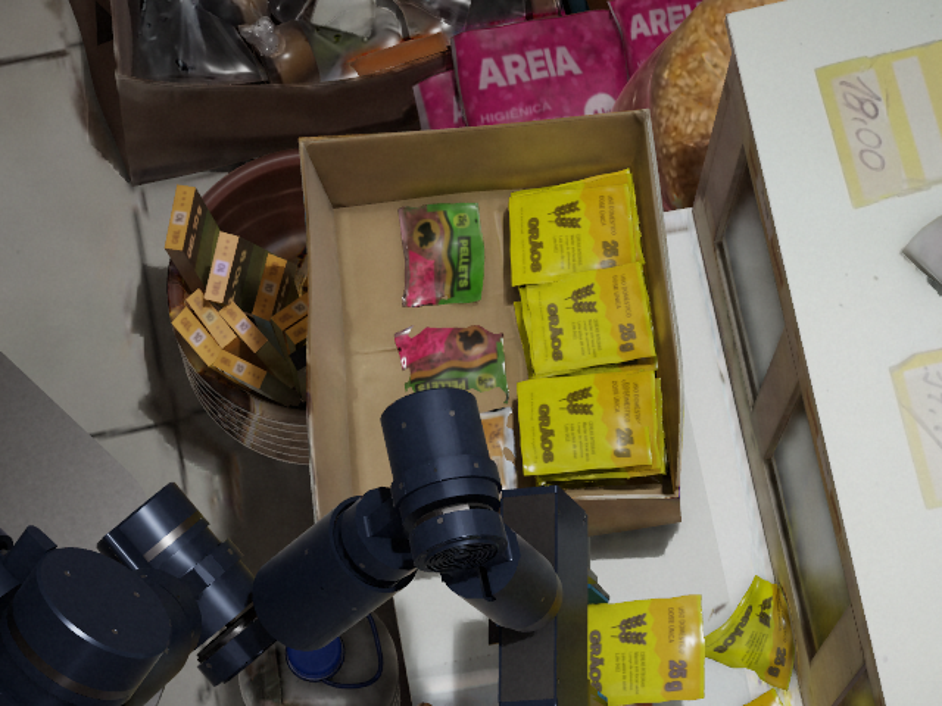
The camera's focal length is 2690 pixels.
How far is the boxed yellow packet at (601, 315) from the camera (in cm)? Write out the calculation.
Physical span ≈ 10.1 cm
Edge pixels: (531, 328), (647, 308)
Span in pixels = √((647 - 531)² + (328 - 308)²) = 118 px
Depth = focal length × physical span / span in pixels = 2690 × 10.1 / 118 = 230.2 cm
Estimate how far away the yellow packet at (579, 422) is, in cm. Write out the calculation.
Physical span ≈ 9.5 cm
Edge pixels: (519, 428), (635, 418)
Span in pixels = √((635 - 519)² + (428 - 418)²) = 116 px
Depth = focal length × physical span / span in pixels = 2690 × 9.5 / 116 = 220.3 cm
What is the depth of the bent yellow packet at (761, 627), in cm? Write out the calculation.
Physical span ≈ 7.0 cm
Edge pixels: (744, 667), (779, 588)
Span in pixels = √((779 - 744)² + (667 - 588)²) = 86 px
Depth = focal length × physical span / span in pixels = 2690 × 7.0 / 86 = 219.0 cm
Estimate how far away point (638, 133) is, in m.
2.188
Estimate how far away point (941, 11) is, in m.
1.892
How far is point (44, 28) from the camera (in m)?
3.093
